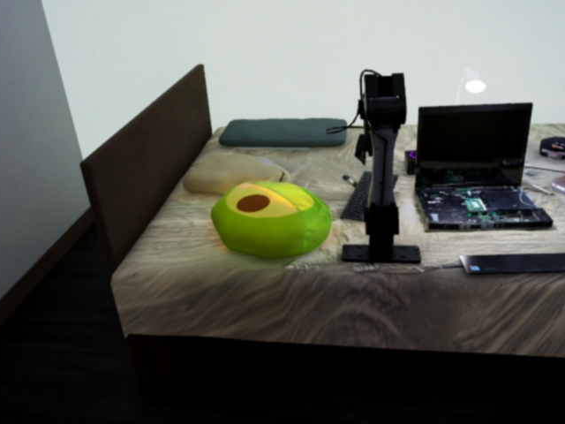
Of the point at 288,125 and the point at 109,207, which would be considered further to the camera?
the point at 288,125

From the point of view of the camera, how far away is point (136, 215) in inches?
60.10

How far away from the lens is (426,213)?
1.477 meters

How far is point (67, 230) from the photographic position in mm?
2356

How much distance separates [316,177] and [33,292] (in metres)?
1.256

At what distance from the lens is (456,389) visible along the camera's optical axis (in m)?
1.527

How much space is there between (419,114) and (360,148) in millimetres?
207

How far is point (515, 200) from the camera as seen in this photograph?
1524 mm

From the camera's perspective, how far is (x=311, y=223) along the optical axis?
4.396 feet

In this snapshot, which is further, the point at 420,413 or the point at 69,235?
the point at 69,235

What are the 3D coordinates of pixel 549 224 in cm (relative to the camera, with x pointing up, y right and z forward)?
(-3.5, 73.9, 140.7)

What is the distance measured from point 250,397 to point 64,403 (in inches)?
22.64

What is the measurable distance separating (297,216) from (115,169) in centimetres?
51.5

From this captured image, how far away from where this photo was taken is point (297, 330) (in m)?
1.366

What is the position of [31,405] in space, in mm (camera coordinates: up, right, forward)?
(-594, -773, 1567)

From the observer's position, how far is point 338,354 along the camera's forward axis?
1.681 m

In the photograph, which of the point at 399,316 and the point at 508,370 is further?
the point at 508,370
